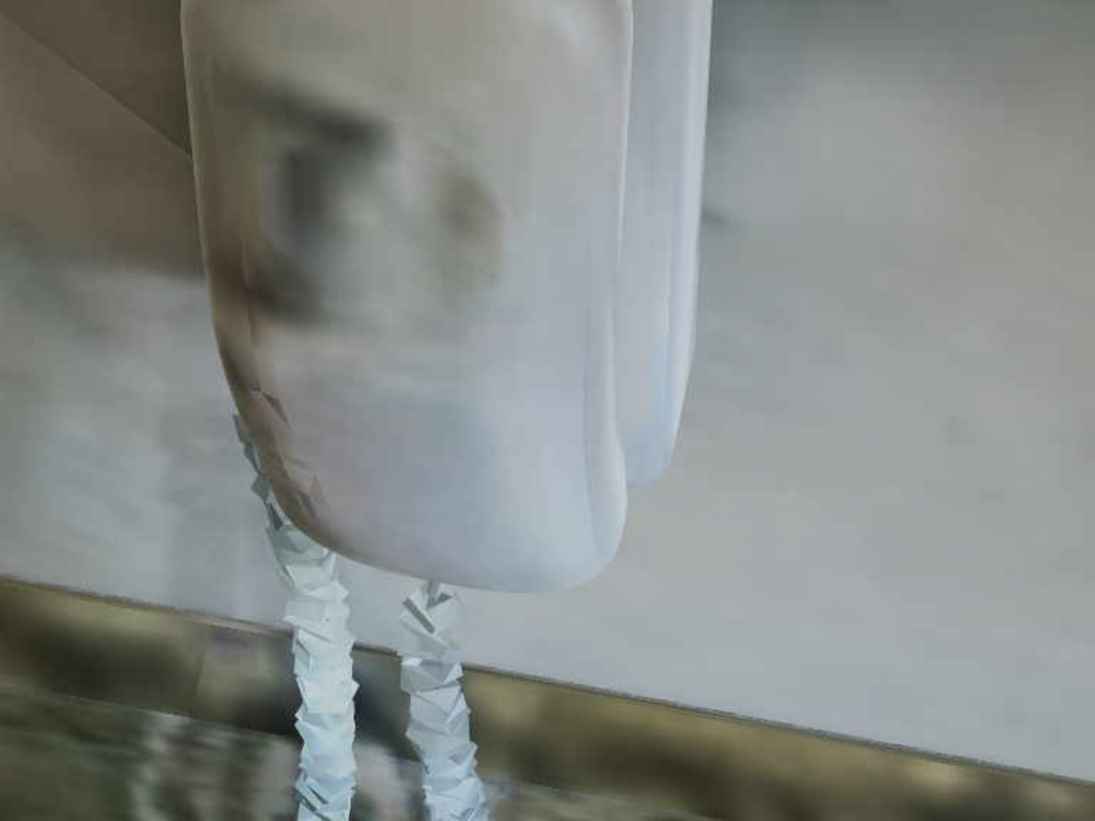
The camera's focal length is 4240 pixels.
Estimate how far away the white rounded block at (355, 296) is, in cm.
59.1
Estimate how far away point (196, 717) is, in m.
0.869
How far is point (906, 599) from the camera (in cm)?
79.5
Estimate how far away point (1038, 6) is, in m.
0.587
